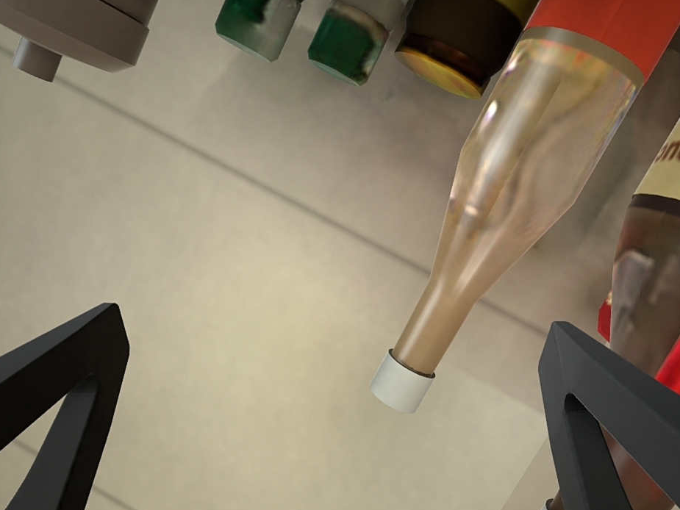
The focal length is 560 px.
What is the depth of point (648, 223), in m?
0.204
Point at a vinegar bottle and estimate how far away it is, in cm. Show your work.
Location: (575, 94)
Edges: (471, 128), (580, 192)
Apparent size = sqrt((580 - 471)^2 + (192 - 128)^2) = 126 px
True size: about 5.4 cm
Distance from the camera = focal length * true size / apparent size = 560 * 5.4 / 126 = 24.0 cm
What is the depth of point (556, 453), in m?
0.109
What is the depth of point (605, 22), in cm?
21.3
